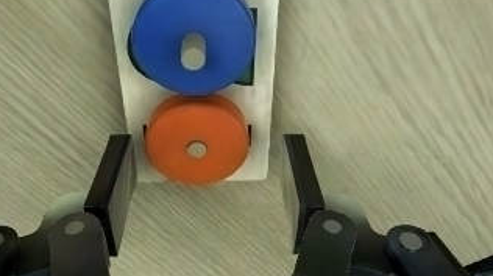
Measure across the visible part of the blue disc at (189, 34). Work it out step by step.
True size ~ 3.7 cm
Edges: (131, 34), (255, 34)
Size in the image = 255 - 131 = 124 px
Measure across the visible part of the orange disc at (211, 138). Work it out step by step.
True size ~ 3.6 cm
Edges: (145, 138), (249, 138)
Size in the image = 249 - 145 = 104 px
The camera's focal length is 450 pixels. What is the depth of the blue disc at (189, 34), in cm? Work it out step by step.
Distance from the camera = focal length * true size / size in the image = 450 * 3.7 / 124 = 13.4 cm
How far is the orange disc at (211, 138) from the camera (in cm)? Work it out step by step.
Distance from the camera = focal length * true size / size in the image = 450 * 3.6 / 104 = 15.6 cm
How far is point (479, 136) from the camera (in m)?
0.186
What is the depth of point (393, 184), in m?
0.200
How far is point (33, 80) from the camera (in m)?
0.167
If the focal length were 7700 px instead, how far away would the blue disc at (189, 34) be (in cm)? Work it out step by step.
Distance from the camera = focal length * true size / size in the image = 7700 * 3.7 / 124 = 229.8 cm
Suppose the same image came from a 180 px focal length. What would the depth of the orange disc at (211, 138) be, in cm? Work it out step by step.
Distance from the camera = focal length * true size / size in the image = 180 * 3.6 / 104 = 6.2 cm
